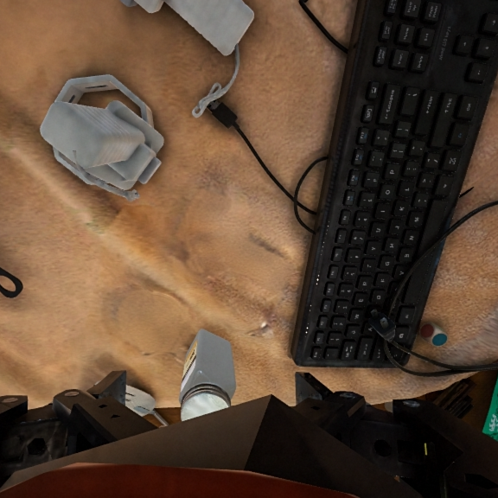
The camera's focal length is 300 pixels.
Looking down the gripper's axis, the fingertips are behind the black cable seen at (386, 331) by 139 mm.
For the tool tip to get to the black keyboard seen at (393, 66), move it 160 mm to the right, 245 mm up and 62 mm forward.
The TCP must translate sideways to align with the small cube, by 246 mm to the right.
